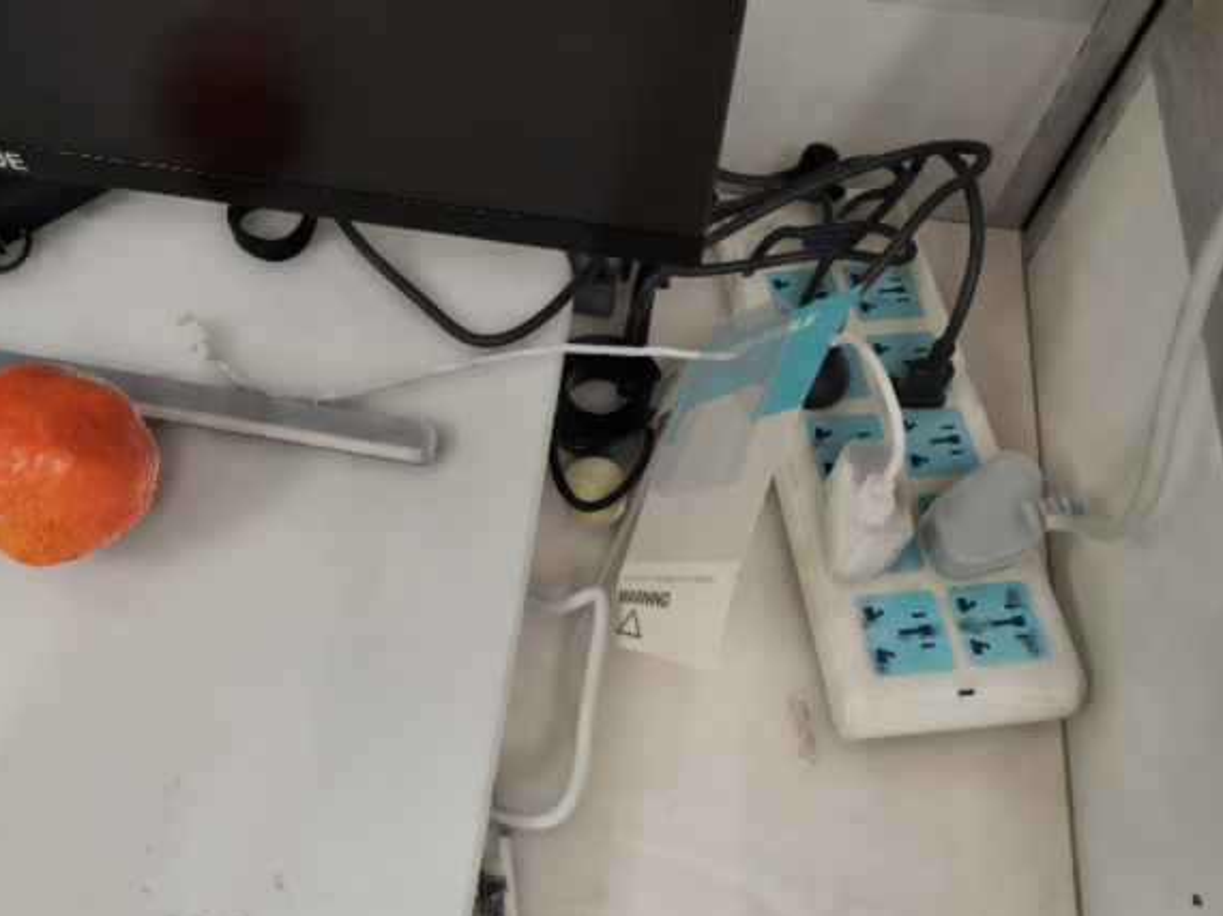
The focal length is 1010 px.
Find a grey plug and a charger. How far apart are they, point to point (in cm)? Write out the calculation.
Grey plug: at (1005, 494), depth ~ 42.0 cm
Charger: at (855, 515), depth ~ 39.7 cm
Offset across the image ~ 7.0 cm
Depth offset = 42.0 - 39.7 = 2.3 cm
Distance = sqrt(offset across the image**2 + depth offset**2) = sqrt(7.0**2 + 2.3**2) = 7.4 cm
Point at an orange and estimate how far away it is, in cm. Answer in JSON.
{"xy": [26, 449], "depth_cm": 34.3}
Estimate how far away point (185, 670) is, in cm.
38.0
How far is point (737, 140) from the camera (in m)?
0.551
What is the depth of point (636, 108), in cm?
31.1
